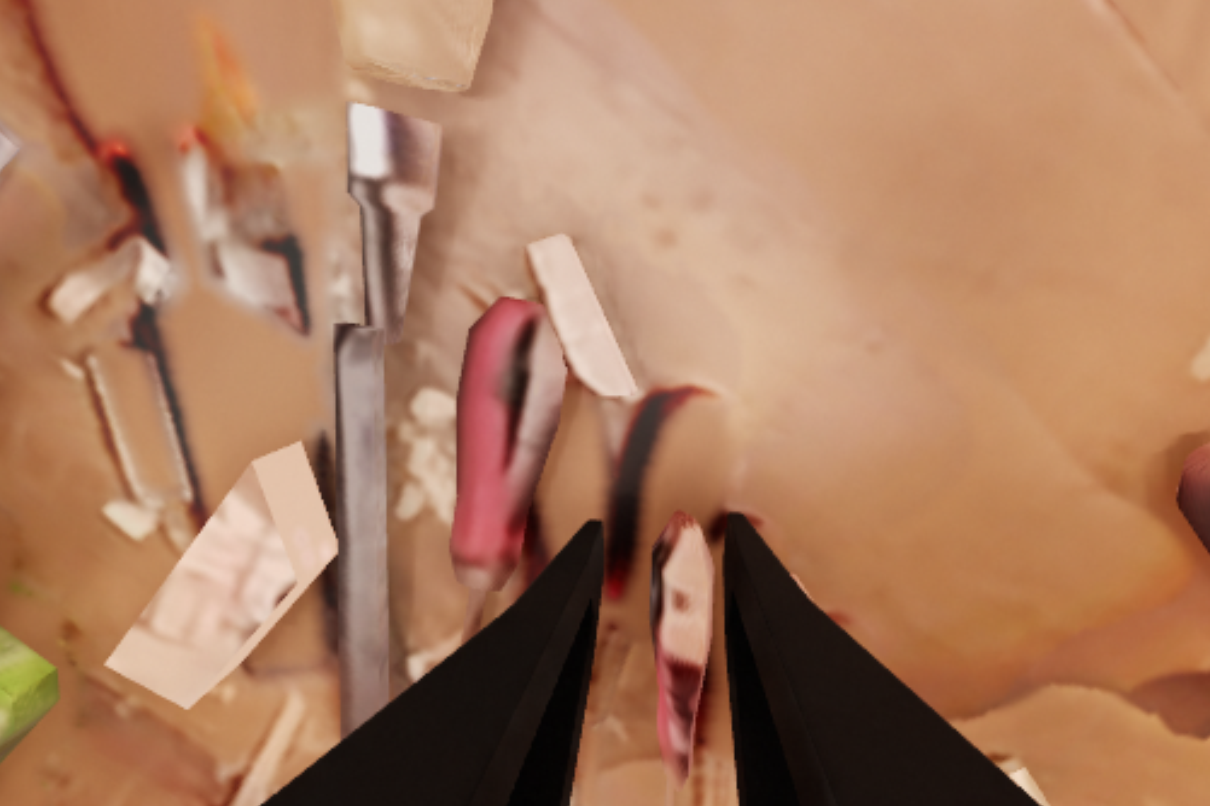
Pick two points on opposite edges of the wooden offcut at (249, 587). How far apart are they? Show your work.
Actual span ≈ 2.2 cm
Edges: (190, 545), (284, 612)
Span in pixels = √((284 - 190)² + (612 - 545)²) = 115 px
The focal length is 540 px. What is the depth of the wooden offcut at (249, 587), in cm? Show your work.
Depth = focal length · actual span / span in pixels = 540 · 2.2 / 115 = 10.3 cm
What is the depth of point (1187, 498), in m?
0.11
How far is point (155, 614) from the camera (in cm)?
10.5
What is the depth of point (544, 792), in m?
0.08
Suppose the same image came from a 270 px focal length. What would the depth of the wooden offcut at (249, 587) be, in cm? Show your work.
Depth = focal length · actual span / span in pixels = 270 · 2.2 / 115 = 5.2 cm
